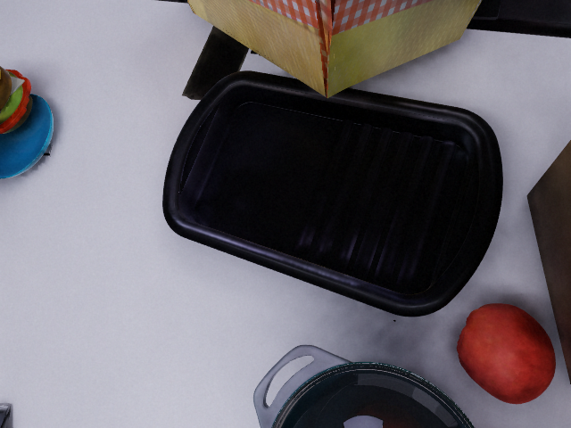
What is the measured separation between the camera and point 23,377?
37.3 cm

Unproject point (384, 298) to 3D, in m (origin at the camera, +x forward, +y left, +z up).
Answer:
(0.277, -0.065, -0.055)

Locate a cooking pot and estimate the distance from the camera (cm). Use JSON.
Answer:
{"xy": [323, 364], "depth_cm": 22.9}

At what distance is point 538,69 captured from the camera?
32.4 cm

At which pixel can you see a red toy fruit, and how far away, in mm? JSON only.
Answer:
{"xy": [514, 370], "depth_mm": 233}

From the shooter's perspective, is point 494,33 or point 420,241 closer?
point 420,241

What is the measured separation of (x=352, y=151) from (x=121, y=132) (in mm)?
235

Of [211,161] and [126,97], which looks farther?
[126,97]

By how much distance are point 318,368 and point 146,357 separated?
0.587 ft

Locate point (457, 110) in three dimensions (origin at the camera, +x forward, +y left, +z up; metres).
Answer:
(0.301, -0.122, 0.074)

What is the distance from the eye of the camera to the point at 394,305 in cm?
27.4

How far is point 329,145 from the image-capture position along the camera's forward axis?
0.352 m

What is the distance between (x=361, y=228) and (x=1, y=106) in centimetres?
37.7

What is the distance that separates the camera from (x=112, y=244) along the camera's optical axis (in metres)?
0.387

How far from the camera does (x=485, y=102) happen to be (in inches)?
12.92

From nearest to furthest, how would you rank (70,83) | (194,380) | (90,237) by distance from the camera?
(194,380), (90,237), (70,83)

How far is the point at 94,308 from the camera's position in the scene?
373mm

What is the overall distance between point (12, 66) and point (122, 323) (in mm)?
353

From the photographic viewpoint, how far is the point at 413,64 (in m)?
0.355

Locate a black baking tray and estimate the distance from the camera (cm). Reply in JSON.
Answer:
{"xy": [348, 176], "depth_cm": 33.7}
